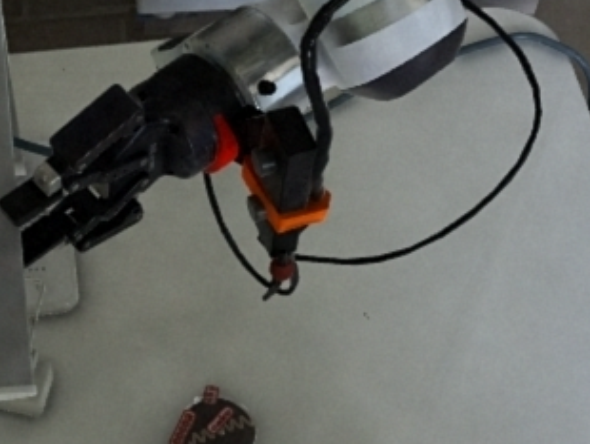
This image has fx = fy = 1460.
Between the point at x=353, y=330 and the point at x=311, y=208, which is further from where the shot was taken?
the point at x=353, y=330
Judging from the image, how far is the point at x=353, y=330 from the point at x=61, y=113?
about 0.37 m
At what distance from the camera does the point at x=539, y=351 appear?
about 1.36 m
the depth at the point at x=61, y=113?
about 1.46 m
Tell me the distance between the camera and the point at x=453, y=94.
about 1.51 m
